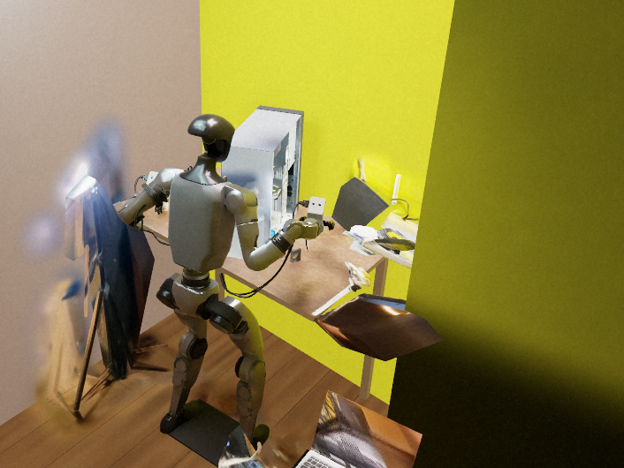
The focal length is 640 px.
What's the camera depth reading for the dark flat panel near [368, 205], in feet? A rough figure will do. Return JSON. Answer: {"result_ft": 8}
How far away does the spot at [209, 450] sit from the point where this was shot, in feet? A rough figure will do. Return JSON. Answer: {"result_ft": 8}
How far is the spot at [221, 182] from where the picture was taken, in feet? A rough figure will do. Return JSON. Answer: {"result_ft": 6}
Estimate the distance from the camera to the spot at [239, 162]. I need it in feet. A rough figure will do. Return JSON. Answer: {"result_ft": 7}
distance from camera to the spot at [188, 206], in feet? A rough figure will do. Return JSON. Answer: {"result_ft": 6}
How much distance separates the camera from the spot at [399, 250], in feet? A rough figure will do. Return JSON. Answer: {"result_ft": 7}
